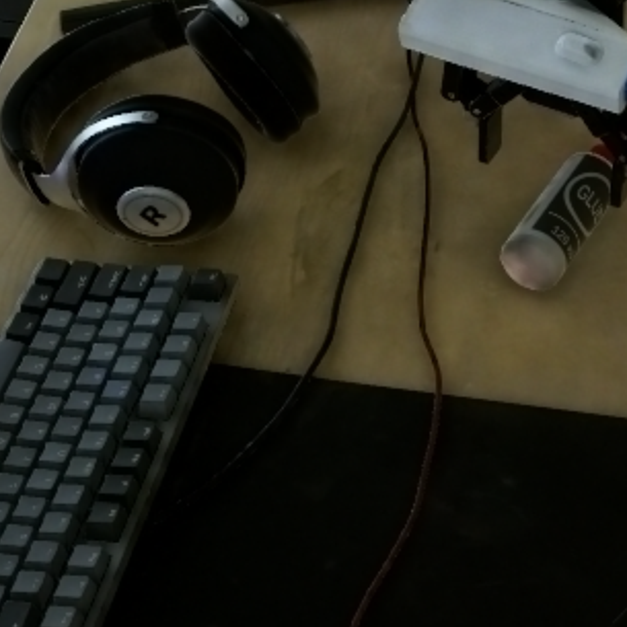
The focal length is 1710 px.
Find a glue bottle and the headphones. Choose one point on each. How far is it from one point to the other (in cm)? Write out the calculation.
Glue bottle: at (554, 229), depth ~ 108.1 cm
Headphones: at (149, 161), depth ~ 105.3 cm
Gap across the image ~ 25.3 cm
Depth gap = 108.1 - 105.3 = 2.8 cm
Distance = sqrt(gap across the image**2 + depth gap**2) = sqrt(25.3**2 + 2.8**2) = 25.5 cm
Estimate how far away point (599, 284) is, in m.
1.102
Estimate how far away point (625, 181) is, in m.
1.073
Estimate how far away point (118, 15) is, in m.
1.219
